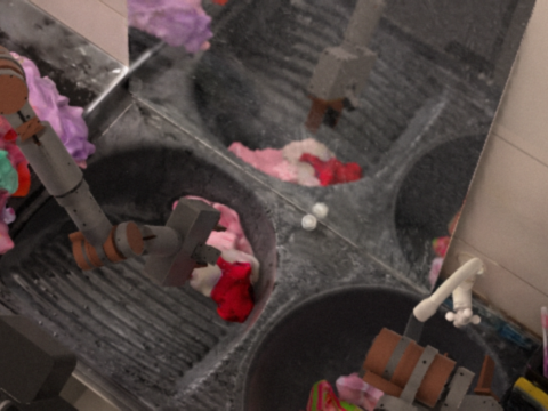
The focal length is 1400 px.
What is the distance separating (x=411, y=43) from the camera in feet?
6.410

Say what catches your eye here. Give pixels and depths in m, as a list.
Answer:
- red garment (235, 297): 2.491 m
- white tap (474, 264): 2.111 m

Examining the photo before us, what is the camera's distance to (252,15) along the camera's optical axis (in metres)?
2.153

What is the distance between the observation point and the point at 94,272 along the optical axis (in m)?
2.467

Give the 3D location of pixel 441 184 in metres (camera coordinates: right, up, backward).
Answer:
(0.256, 0.032, -2.147)

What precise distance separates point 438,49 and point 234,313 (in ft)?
2.468

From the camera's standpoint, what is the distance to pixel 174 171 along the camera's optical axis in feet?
8.423

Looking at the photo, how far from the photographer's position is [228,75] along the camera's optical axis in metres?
2.321

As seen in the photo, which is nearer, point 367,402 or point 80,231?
point 80,231

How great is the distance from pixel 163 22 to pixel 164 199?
40.6cm

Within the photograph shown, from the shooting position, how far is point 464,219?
2.224m

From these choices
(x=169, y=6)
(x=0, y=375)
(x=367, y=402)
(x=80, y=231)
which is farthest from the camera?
(x=367, y=402)

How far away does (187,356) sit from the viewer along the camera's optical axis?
2.385m

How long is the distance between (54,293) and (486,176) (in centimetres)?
79.1

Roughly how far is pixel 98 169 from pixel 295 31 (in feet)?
1.907

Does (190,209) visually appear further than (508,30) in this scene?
Yes

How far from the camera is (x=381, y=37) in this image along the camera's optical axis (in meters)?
1.986

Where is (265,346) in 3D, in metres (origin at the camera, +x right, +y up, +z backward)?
(-0.015, -0.239, -2.365)
